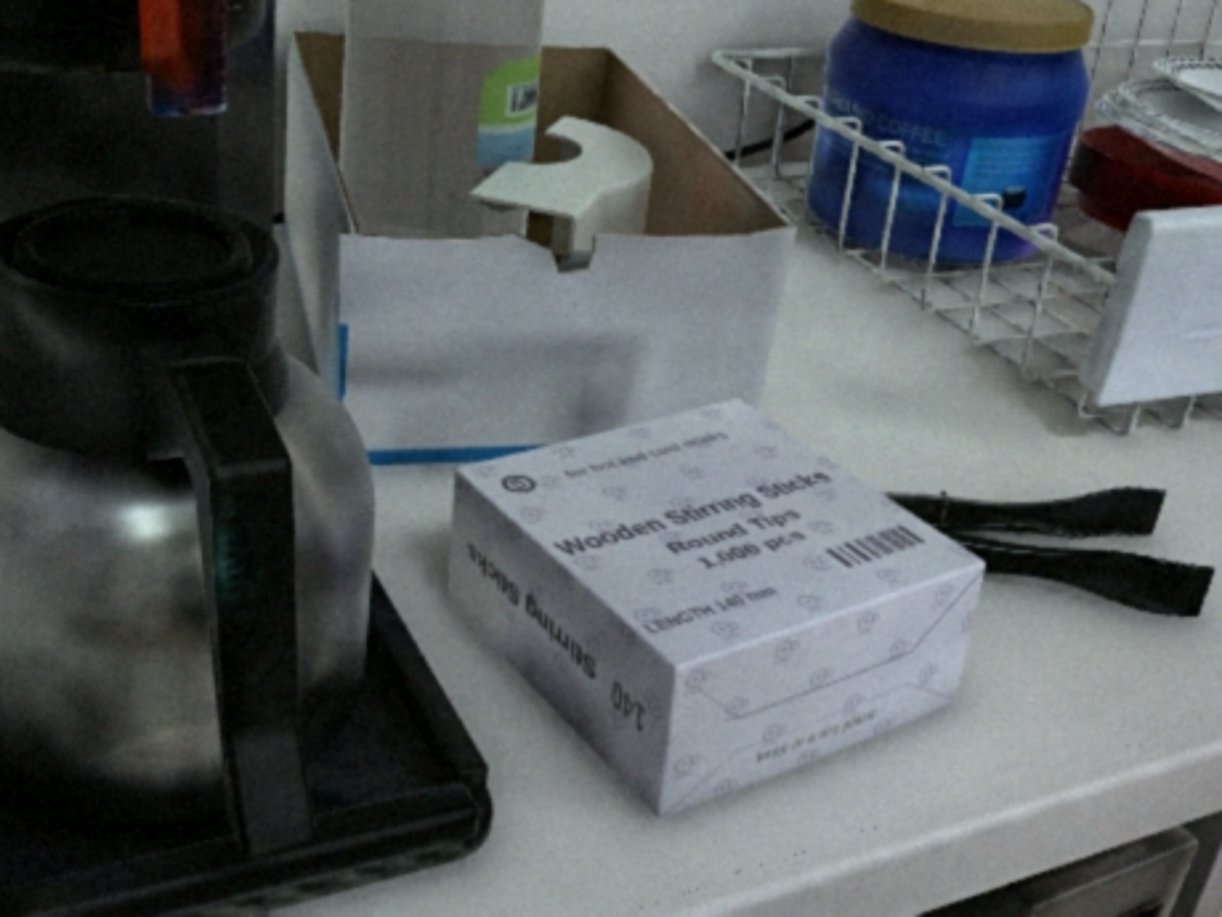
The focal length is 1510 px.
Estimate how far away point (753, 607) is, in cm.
52.1
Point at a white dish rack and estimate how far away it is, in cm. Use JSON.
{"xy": [1199, 280], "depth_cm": 73.4}
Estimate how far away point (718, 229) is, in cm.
78.6
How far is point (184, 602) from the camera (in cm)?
44.6
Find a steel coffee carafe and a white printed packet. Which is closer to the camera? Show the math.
Steel coffee carafe: pixel (216, 580), depth: about 39.9 cm
White printed packet: pixel (766, 620), depth: about 51.5 cm
Comparison: 39.9 < 51.5
Answer: steel coffee carafe
